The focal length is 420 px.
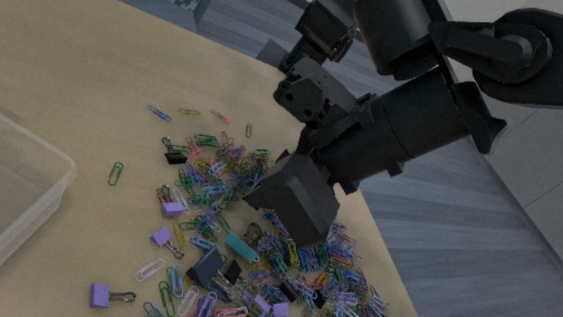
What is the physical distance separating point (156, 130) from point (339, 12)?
35.1cm

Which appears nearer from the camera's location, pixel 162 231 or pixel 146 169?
pixel 162 231

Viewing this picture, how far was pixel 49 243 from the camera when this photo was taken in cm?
28.8

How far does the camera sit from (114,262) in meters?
0.307

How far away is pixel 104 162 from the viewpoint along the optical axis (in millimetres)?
363

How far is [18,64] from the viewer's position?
0.380 metres

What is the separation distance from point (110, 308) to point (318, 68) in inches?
9.51

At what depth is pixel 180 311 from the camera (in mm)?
311

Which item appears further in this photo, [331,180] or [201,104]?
[201,104]

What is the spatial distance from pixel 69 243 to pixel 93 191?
5.3cm

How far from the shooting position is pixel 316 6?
636 mm

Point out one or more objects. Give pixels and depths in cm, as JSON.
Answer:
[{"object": "small dark binder clip", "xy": [286, 288], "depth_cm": 37.6}, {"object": "small purple binder clip", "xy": [96, 298], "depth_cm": 27.6}, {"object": "dark blue binder clip", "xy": [209, 268], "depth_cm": 33.8}, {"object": "teal binder clip", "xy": [242, 246], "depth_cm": 37.2}]

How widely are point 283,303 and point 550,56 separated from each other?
27.0cm

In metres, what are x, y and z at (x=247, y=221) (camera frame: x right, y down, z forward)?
(-0.034, 0.063, 0.417)

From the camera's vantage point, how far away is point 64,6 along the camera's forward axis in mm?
478

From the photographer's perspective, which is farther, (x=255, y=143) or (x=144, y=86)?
(x=255, y=143)

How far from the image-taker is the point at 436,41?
0.278 meters

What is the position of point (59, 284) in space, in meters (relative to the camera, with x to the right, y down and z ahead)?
(-0.147, 0.083, 0.275)
